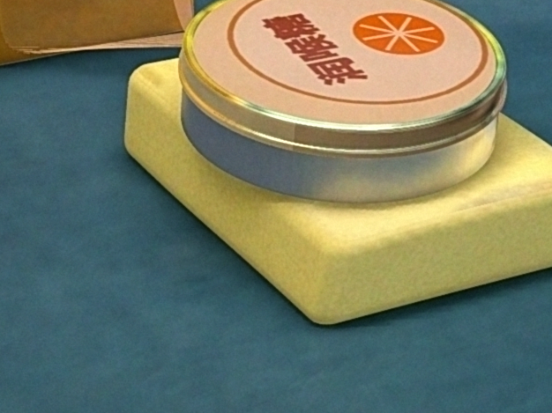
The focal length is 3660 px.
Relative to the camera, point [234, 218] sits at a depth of 86 centimeters.
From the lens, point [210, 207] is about 87 centimeters away.
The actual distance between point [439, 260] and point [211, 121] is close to 6 centimeters.
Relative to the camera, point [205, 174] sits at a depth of 87 centimeters.
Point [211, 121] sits 85 centimeters from the camera.
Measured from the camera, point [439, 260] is 84 centimeters away.
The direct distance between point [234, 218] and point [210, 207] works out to 1 centimeter.
